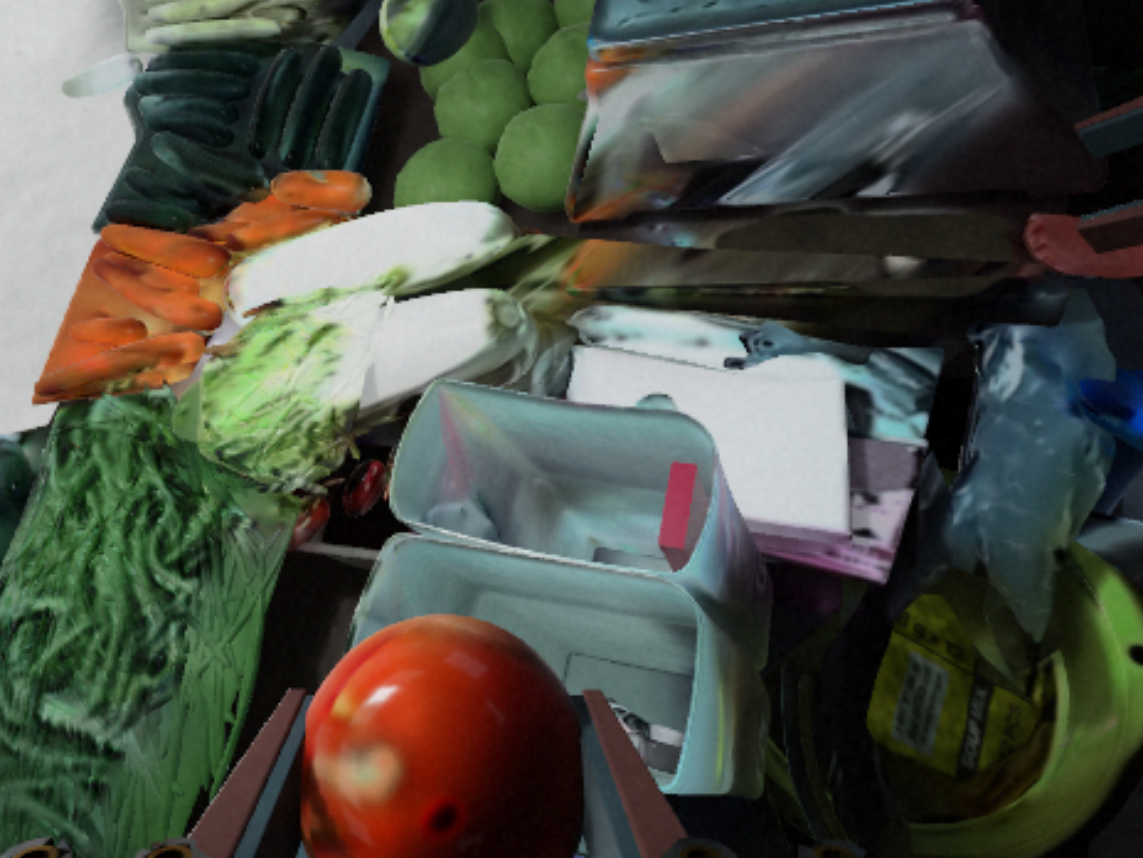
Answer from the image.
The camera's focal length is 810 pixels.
Question: Is the yellow sachet seen at (954, 708) more than 6 inches in width? Format: JSON
Answer: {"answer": false}

Question: I need to know which of the red tomato seen at (397, 748) and the yellow sachet seen at (954, 708) is farther from the camera. Format: JSON
Answer: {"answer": "yellow sachet"}

Question: Compute the depth of the yellow-green plastic basin seen at (1102, 600) in camera coordinates. [inches] No need to be exact. Format: JSON
Answer: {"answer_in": 20}

Question: Any idea how far the red tomato seen at (397, 748) is from the yellow-green plastic basin seen at (1102, 600) (inches)? No need to be exact. Format: JSON
Answer: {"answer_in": 22}

Question: What is the distance between the camera and the translucent plastic bag seen at (1035, 484) (inches)? No need to be exact. Format: JSON
Answer: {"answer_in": 20}

